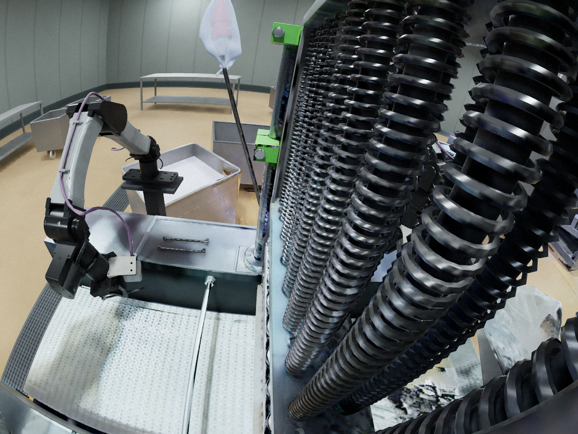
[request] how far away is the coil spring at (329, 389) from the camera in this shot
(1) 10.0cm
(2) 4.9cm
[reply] 1
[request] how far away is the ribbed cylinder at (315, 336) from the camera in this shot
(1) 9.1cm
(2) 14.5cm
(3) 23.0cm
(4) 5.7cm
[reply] 2
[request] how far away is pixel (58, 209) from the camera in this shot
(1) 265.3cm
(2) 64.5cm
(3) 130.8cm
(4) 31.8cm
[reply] 4
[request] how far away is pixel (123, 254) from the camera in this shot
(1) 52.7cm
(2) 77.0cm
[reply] 1
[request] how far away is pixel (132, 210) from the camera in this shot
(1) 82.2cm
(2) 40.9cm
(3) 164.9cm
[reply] 3
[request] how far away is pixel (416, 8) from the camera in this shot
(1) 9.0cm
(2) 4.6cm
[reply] 1
